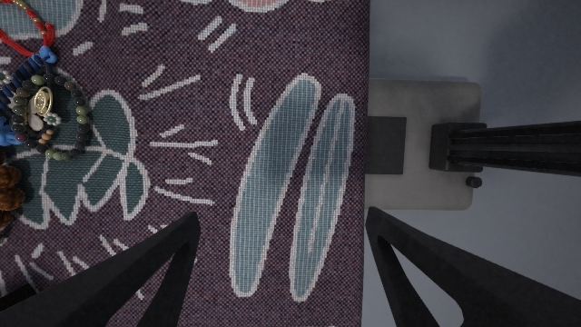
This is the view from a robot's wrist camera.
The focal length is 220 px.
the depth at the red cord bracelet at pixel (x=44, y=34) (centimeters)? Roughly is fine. about 19 centimeters
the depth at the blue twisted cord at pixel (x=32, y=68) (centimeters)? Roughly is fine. about 19 centimeters
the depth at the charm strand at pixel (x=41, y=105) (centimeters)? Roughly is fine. about 19 centimeters
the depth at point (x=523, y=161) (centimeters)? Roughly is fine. about 48 centimeters
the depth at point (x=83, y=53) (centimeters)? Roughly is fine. about 20 centimeters
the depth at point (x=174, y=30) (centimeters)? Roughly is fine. about 20 centimeters
